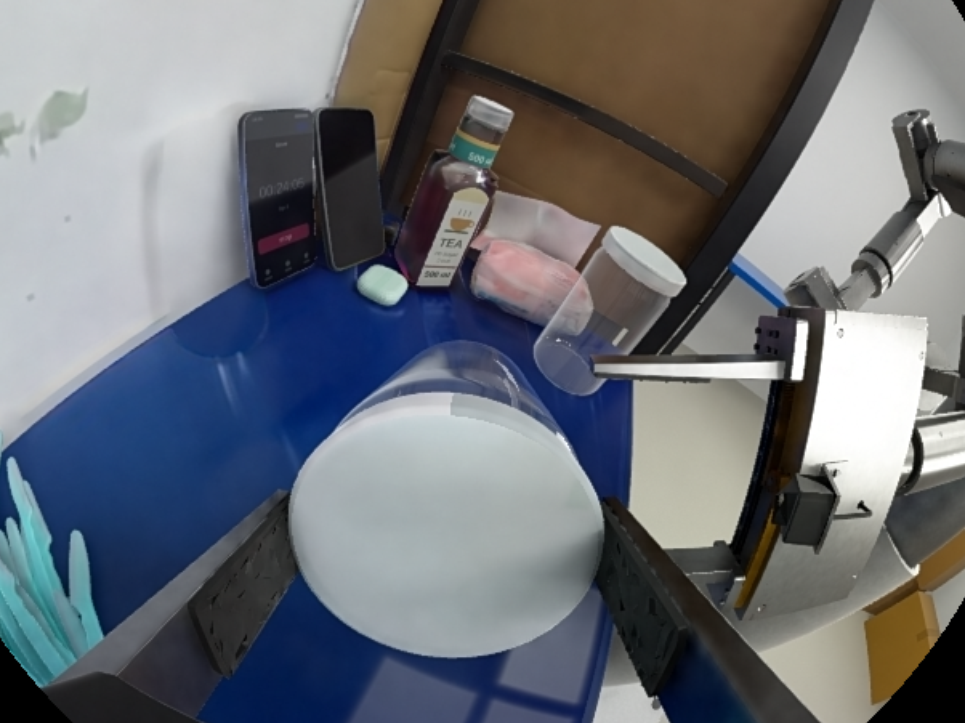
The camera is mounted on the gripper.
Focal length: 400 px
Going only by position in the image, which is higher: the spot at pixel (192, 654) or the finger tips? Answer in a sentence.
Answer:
In the image, the finger tips appear higher than the spot at pixel (192, 654).
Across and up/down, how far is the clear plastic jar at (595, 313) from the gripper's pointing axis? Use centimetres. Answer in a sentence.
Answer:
To center the clear plastic jar at (595, 313) on the tool axis, the gripper moves 11.5 centimeters to the right and 5.7 centimeters up.
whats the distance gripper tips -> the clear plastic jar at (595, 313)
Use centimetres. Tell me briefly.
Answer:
26.8 centimeters away.
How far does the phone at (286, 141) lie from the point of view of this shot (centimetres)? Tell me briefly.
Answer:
Roughly 28.3 centimeters.
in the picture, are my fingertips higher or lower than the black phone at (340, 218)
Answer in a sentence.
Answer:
The fingertips are lower in the picture.
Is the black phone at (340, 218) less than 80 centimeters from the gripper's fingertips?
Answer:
yes
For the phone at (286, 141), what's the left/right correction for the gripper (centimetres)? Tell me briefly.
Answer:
For the phone at (286, 141): 14.5 centimeters to the left.
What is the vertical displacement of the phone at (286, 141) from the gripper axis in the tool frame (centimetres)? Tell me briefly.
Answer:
Roughly 19.9 centimeters up.
